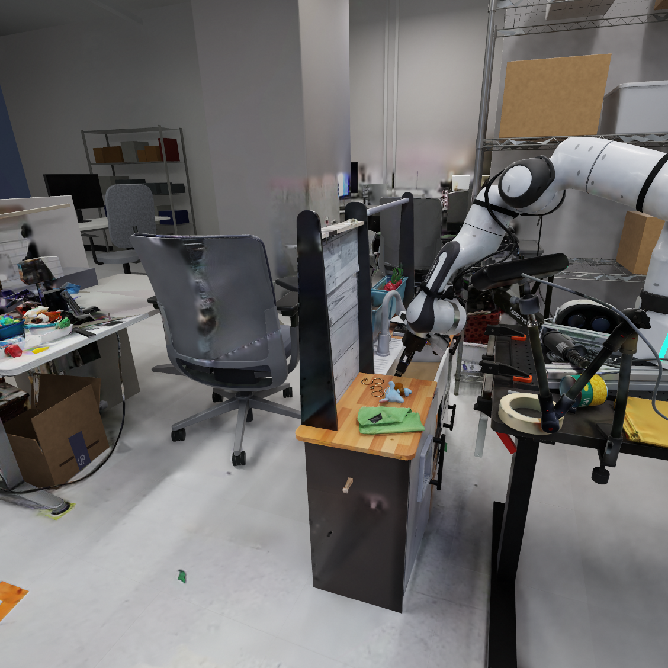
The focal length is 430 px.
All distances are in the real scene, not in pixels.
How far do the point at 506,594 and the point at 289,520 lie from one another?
2.459ft

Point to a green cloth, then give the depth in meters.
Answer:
[382,424], 1.067 meters

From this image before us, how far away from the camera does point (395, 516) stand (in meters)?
1.081

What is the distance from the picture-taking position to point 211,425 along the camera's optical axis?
217.8 centimetres

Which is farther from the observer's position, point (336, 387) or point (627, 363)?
point (336, 387)

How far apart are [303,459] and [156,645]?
0.863 metres

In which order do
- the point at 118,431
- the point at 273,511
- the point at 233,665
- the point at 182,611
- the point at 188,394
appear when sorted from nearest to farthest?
the point at 233,665 → the point at 182,611 → the point at 273,511 → the point at 118,431 → the point at 188,394

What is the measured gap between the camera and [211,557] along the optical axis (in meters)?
1.407

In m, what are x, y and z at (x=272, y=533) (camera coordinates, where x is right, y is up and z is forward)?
(-0.214, -0.702, 1.492)

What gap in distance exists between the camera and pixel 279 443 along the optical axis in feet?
6.597

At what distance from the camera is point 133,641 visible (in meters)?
1.157

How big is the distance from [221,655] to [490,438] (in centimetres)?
139.9

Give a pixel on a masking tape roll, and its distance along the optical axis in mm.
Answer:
[508,400], 821 mm

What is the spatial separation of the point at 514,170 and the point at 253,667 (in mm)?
1371

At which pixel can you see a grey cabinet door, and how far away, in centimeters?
(417, 477), 114.3 centimeters

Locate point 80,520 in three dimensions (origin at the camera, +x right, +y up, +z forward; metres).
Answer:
(-0.930, -0.687, 1.589)

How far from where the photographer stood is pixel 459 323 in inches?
46.95

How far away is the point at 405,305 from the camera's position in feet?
6.384

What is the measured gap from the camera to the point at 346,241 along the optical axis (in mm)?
1134

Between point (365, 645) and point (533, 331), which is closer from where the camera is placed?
point (533, 331)
